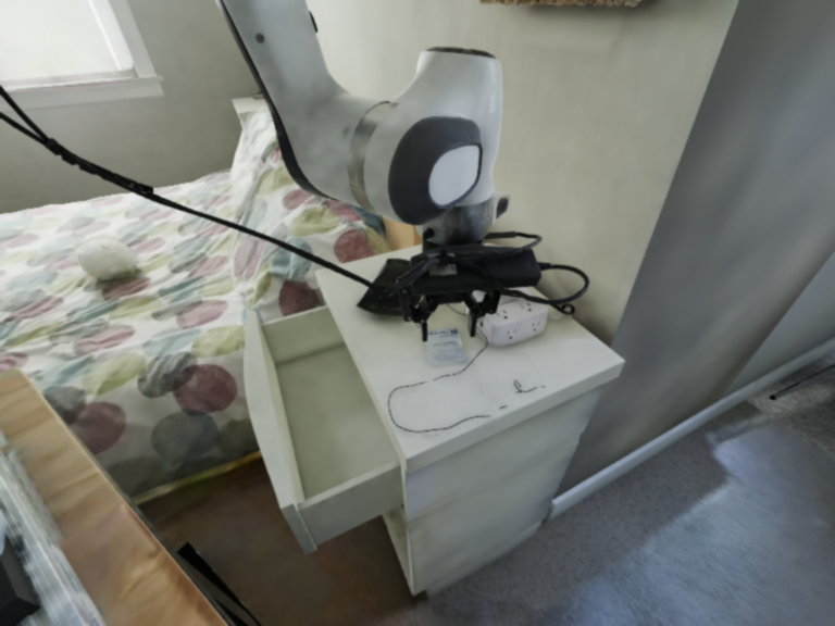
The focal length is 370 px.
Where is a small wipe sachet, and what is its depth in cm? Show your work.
Location: (448, 351)
Endpoints: (425, 348), (461, 344)
Size in pixels = sqrt((461 - 425)**2 + (348 - 344)**2) = 36 px
Physical size ~ 5.8 cm
Depth = focal length * physical size / size in pixels = 370 * 5.8 / 36 = 59.6 cm
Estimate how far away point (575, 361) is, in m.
0.56
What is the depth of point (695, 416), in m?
1.15
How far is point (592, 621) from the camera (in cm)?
85.4
